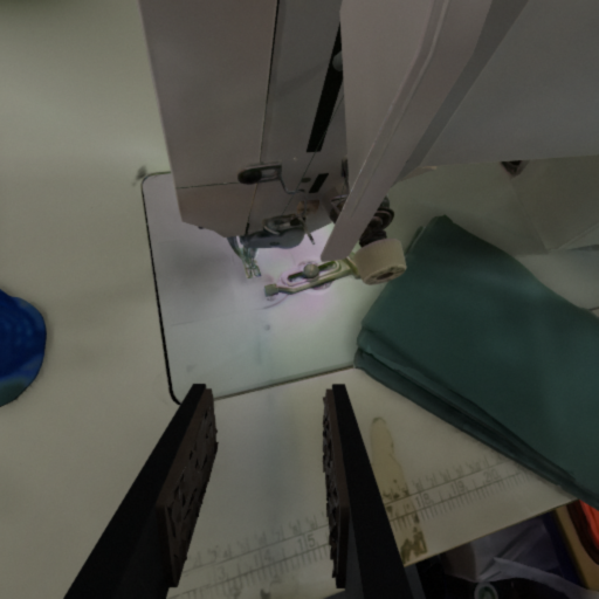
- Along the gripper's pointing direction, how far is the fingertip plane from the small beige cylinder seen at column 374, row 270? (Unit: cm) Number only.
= 4.1
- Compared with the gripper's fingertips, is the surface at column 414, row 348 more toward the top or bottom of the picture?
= top
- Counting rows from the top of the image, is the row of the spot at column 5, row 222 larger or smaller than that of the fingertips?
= smaller
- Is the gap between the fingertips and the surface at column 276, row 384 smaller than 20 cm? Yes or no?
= yes
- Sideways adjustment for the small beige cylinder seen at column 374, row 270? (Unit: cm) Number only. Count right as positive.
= 3.9
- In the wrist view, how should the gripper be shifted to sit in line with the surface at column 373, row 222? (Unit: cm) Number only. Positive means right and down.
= [4.1, -5.6]
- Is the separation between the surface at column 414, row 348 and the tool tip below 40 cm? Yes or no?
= yes
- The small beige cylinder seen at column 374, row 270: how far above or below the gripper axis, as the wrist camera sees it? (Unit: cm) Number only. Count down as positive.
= -3.9
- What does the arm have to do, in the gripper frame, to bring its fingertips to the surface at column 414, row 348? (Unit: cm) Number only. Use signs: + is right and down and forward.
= [9.0, 4.1, 13.7]
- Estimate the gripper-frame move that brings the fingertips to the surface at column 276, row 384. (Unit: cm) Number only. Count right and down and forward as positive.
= [-0.6, 5.9, 12.0]
